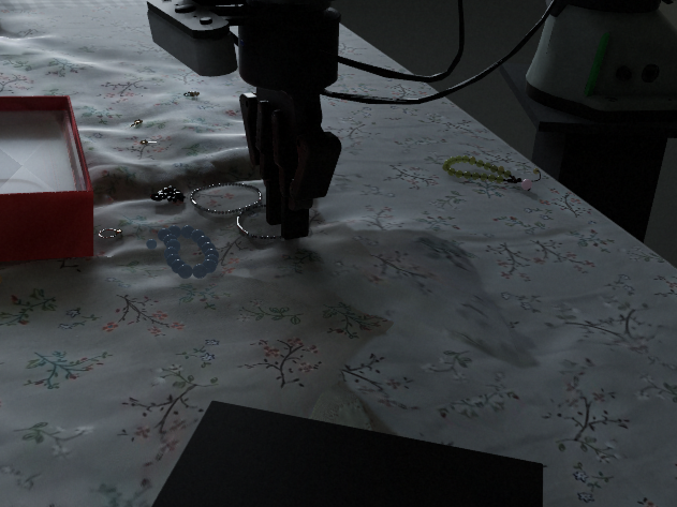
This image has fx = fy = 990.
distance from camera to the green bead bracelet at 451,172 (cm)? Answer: 96.9
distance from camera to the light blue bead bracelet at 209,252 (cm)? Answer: 79.2
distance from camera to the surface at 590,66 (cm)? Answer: 113.5
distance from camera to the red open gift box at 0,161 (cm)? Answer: 84.4
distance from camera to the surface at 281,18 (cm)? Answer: 71.8
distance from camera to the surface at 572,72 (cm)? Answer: 115.1
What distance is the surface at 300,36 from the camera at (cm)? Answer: 72.4
